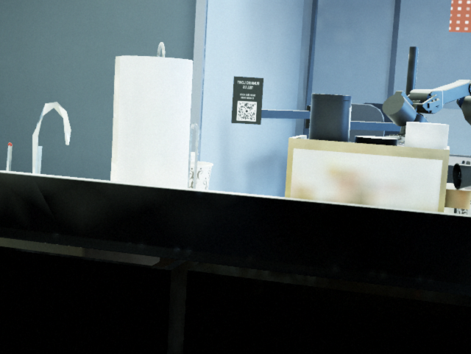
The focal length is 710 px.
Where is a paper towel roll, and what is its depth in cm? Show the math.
Location: (140, 144)
Edges: (113, 119), (189, 123)
Apparent size = sqrt((189 - 113)^2 + (123 - 119)^2) = 76 px
True size: about 14.6 cm
Distance from the camera = focal length * true size / apparent size = 710 * 14.6 / 76 = 136.4 cm
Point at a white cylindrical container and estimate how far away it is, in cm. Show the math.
Location: (425, 132)
Edges: (405, 133), (448, 137)
Apparent size = sqrt((448 - 405)^2 + (137 - 133)^2) = 43 px
True size: about 6.6 cm
Distance from the camera = focal length * true size / apparent size = 710 * 6.6 / 43 = 109.0 cm
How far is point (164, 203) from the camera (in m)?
1.228
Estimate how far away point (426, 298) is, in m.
1.209
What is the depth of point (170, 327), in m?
1.263
